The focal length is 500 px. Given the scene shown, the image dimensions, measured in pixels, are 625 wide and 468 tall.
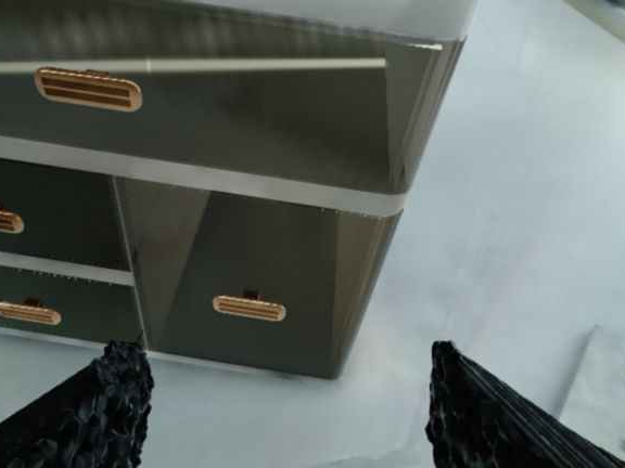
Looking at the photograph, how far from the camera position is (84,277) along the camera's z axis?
0.753 ft

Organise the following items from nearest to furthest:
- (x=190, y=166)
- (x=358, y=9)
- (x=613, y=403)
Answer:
(x=358, y=9) < (x=190, y=166) < (x=613, y=403)

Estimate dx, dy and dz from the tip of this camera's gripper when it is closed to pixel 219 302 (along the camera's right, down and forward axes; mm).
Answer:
(-36, 4, 120)

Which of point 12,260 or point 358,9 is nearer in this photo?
point 358,9

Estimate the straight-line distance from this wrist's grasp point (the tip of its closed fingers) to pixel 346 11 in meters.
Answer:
0.095

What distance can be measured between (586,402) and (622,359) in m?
0.046

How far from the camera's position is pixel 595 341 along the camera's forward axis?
31.8 cm

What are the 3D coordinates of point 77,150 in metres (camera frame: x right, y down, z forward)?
(-0.085, -0.030, 0.176)

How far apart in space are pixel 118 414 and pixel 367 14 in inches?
4.49

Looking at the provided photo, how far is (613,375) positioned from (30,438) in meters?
0.327

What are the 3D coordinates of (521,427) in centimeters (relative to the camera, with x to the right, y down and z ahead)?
(2.6, 2.5, 6.5)

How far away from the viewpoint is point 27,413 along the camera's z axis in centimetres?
6.4

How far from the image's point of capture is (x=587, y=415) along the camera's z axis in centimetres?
28.1

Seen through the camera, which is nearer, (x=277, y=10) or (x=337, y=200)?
(x=277, y=10)

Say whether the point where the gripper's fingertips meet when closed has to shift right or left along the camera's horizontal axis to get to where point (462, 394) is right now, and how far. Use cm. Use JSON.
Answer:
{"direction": "right", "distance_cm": 2.9}

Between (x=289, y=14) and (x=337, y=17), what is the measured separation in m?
0.013

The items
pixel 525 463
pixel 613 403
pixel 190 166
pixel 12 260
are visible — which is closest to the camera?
pixel 525 463

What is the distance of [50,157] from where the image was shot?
0.179 meters

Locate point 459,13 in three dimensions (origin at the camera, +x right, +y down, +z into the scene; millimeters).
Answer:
(38, -58, 134)

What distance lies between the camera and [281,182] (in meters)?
0.179

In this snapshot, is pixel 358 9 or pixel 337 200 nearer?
pixel 358 9

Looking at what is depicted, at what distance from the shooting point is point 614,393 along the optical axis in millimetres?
294

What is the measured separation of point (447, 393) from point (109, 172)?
14.5cm

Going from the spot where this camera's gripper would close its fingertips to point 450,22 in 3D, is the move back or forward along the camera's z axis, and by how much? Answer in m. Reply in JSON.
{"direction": "forward", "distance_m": 0.037}

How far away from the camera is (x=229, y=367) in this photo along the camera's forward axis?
277mm

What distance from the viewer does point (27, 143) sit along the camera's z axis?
0.575 feet
